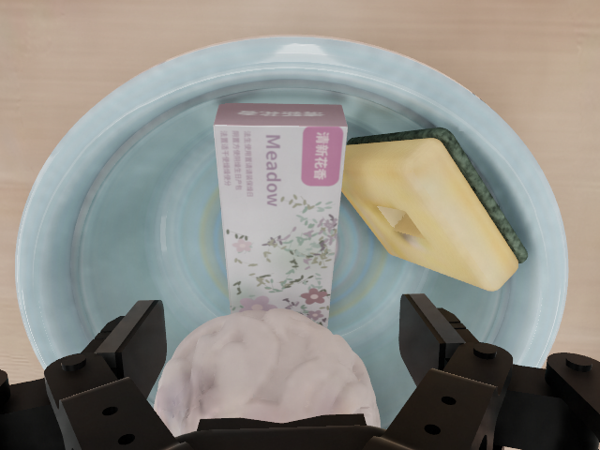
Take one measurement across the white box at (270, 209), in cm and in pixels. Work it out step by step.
Real size ≈ 5.1 cm
Opposite edges: (220, 205), (338, 216)
Size in the image = sqrt((338 - 220)^2 + (216 - 205)^2) = 119 px
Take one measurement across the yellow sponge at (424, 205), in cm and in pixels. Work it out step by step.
Real size ≈ 7.5 cm
Opposite edges: (379, 134), (475, 285)
Size in the image = sqrt((475 - 379)^2 + (285 - 134)^2) = 179 px
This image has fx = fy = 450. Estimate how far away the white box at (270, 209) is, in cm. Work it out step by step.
Distance = focal length * real size / size in the image = 450 * 5.1 / 119 = 19.3 cm
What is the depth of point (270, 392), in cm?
18.7
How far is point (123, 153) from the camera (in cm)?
18.4
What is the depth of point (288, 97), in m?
0.194
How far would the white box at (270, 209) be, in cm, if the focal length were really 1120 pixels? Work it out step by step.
Distance = focal length * real size / size in the image = 1120 * 5.1 / 119 = 48.0 cm
